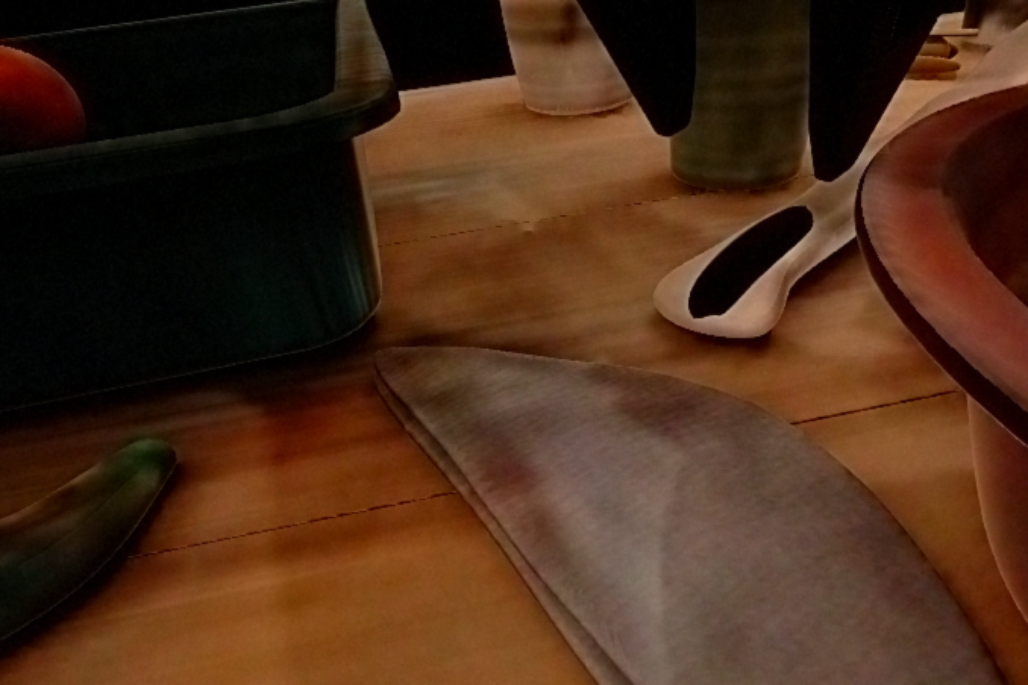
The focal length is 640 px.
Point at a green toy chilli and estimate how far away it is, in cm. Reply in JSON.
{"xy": [100, 512], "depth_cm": 13.4}
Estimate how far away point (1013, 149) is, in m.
0.109
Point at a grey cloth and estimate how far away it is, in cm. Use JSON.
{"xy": [742, 555], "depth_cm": 11.7}
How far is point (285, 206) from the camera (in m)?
0.168
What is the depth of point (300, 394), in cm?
18.6
